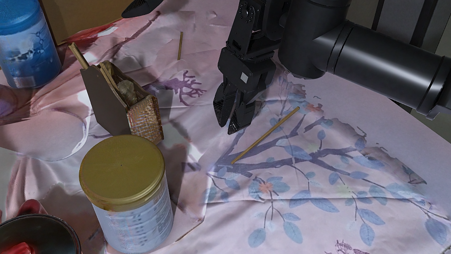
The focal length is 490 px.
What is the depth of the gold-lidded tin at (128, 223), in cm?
81.2
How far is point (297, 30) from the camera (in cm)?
64.8
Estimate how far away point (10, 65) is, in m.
1.036
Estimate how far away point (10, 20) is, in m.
0.966
